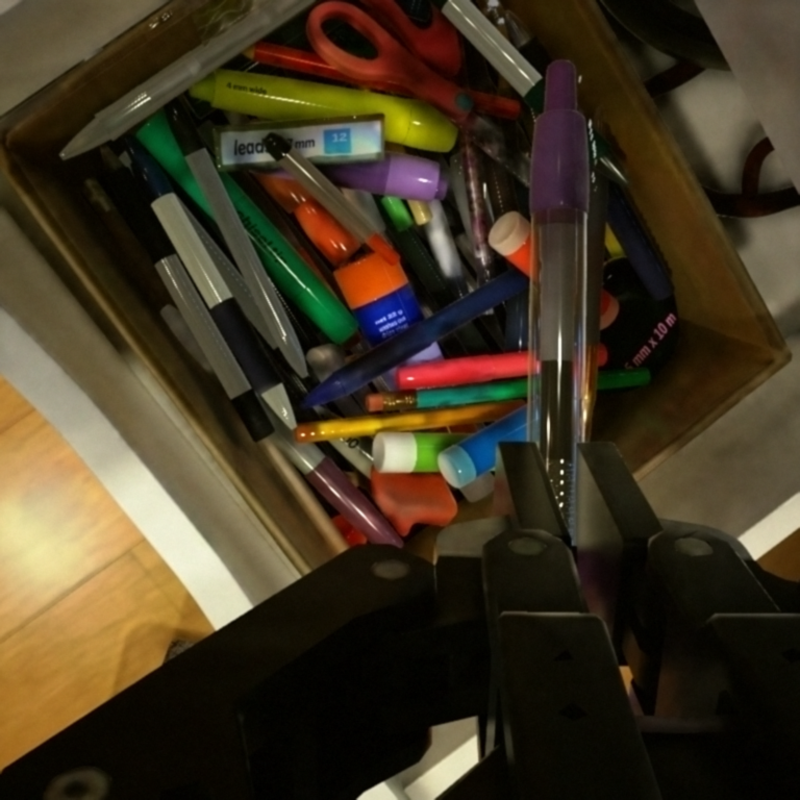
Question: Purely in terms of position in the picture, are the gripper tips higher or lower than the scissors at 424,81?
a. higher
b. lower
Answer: b.

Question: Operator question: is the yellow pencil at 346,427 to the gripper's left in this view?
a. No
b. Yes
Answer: b.

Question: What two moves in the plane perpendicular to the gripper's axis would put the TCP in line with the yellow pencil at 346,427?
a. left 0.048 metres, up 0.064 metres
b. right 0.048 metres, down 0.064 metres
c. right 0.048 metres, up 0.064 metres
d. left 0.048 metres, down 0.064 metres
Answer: d.

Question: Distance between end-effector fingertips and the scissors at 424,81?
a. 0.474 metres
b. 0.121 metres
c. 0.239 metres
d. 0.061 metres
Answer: c.

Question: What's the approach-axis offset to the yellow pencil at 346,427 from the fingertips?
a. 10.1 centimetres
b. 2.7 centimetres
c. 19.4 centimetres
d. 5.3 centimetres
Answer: c.

